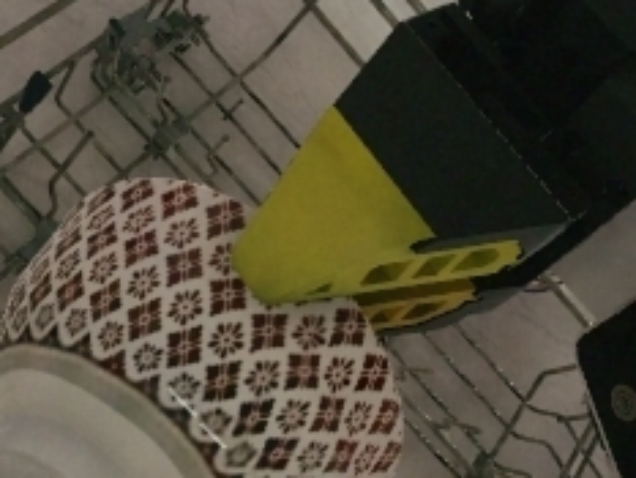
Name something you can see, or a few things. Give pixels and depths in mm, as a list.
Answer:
- brown patterned bowl [102, 375]: 159 mm

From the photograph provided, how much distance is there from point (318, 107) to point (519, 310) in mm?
228

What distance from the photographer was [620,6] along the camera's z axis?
0.180 m

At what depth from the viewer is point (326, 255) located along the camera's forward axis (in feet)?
0.537

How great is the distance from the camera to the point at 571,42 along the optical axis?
0.181m

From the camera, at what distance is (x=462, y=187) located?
0.554 feet

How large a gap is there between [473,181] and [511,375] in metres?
0.479

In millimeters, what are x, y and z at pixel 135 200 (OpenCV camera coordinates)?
(-44, -9, 187)

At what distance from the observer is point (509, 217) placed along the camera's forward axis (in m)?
0.169

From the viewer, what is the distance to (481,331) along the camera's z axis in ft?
2.026

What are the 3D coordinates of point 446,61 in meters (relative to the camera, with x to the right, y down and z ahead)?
(0.032, -0.044, 0.203)

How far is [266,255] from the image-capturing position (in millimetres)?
168

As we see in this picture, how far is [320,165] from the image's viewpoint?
165 mm

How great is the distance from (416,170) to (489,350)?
47.3 cm
